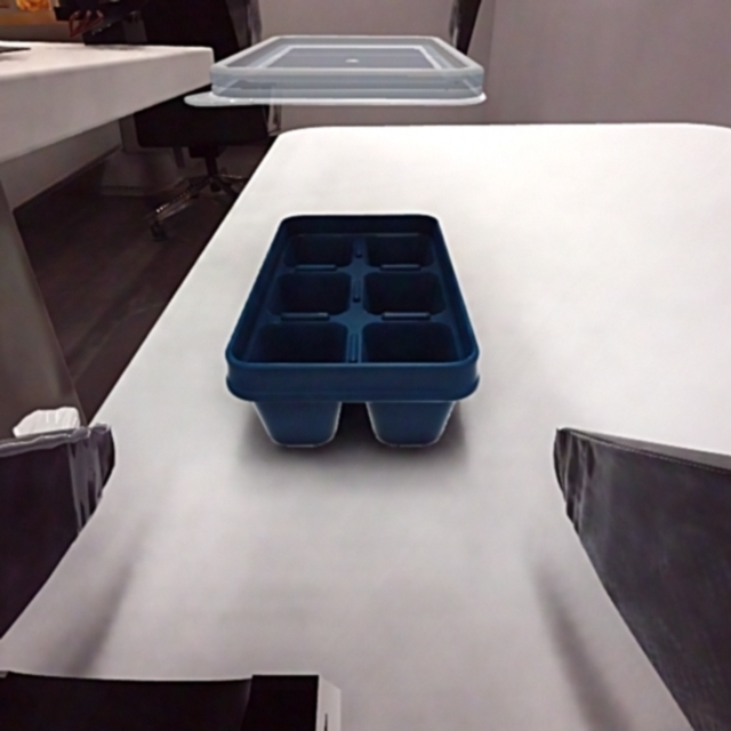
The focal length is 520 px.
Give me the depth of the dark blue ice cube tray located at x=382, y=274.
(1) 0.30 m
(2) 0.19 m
2
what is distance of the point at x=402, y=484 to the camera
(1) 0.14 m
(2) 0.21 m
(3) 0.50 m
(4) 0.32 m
1
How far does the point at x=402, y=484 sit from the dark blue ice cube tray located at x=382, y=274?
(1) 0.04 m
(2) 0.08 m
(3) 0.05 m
2
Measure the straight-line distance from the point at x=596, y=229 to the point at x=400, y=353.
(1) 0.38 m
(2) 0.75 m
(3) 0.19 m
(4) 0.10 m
3
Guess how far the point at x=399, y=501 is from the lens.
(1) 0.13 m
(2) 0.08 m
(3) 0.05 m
1
